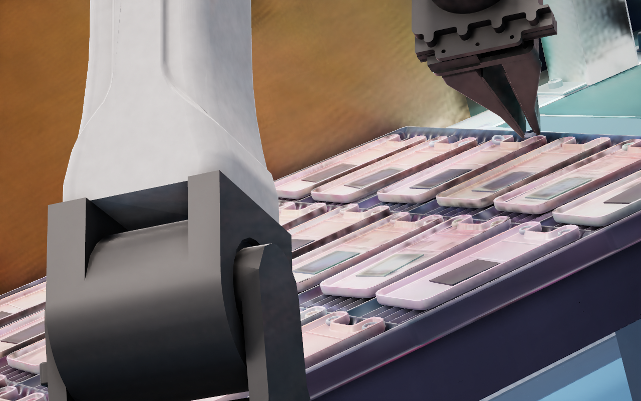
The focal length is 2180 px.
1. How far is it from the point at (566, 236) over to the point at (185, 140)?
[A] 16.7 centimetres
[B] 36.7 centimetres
[B] 36.7 centimetres
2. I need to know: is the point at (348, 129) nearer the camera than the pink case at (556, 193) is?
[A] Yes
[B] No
[B] No
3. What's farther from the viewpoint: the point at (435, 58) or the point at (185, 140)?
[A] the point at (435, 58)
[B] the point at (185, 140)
[A] the point at (435, 58)
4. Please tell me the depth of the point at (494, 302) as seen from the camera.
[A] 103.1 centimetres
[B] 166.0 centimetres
[A] 103.1 centimetres
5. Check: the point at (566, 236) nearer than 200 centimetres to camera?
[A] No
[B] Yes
[B] Yes
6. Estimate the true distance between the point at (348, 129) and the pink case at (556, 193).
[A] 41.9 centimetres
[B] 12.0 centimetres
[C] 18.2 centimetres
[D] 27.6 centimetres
[D] 27.6 centimetres
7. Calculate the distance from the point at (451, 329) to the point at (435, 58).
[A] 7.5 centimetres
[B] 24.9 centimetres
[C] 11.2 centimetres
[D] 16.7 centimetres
[B] 24.9 centimetres
